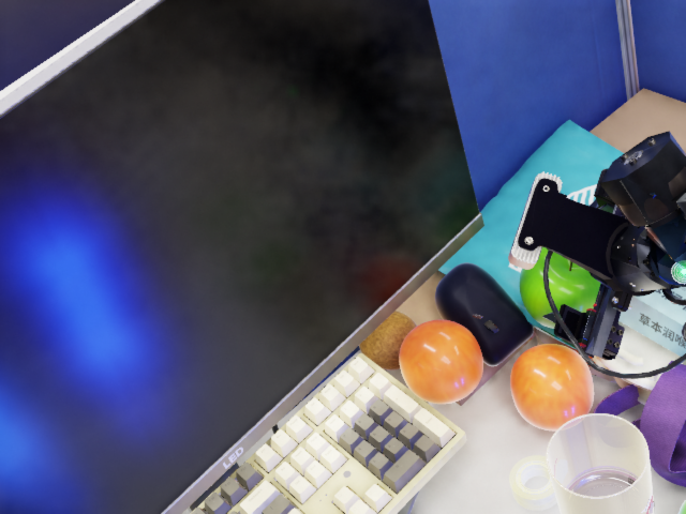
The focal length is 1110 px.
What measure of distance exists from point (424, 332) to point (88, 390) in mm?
353

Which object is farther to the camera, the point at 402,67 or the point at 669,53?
the point at 669,53

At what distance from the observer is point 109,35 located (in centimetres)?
64.6

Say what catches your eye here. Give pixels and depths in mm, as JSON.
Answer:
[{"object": "orange red fruit", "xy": [441, 373], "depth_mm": 976}, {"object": "transparent tape", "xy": [523, 494], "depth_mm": 951}]

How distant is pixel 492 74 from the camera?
1.100m

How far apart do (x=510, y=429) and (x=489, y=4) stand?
0.401 m

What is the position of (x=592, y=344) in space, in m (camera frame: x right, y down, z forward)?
(0.204, 0.071, 0.907)

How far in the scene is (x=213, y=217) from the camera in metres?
0.756

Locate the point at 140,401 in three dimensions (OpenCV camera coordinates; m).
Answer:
(-0.141, 0.101, 0.775)

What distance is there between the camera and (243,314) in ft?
2.669

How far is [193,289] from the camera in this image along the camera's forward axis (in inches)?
30.27

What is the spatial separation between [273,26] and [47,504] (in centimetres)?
35.6

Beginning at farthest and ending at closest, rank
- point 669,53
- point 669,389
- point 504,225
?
point 669,53 → point 504,225 → point 669,389

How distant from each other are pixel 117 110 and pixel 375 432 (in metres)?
0.436

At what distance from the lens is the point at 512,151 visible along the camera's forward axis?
1.173 meters

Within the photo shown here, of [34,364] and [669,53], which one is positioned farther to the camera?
[669,53]

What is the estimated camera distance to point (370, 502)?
3.128ft

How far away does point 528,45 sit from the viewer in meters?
1.119
